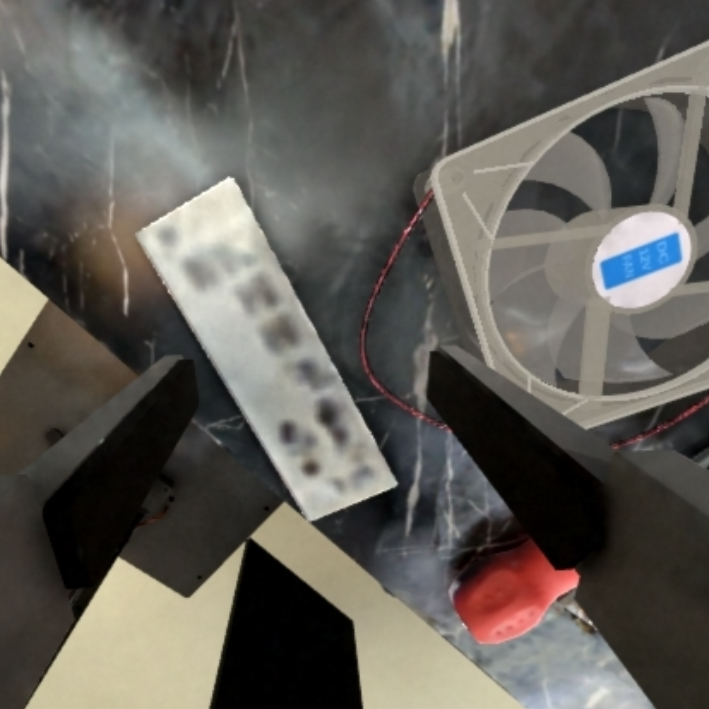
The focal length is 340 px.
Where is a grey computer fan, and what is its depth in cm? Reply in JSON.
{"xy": [554, 319], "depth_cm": 13.6}
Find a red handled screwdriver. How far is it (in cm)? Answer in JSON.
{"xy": [519, 588], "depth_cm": 16.6}
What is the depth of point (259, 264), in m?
0.145
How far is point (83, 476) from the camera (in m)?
0.041
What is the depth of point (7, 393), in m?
0.556
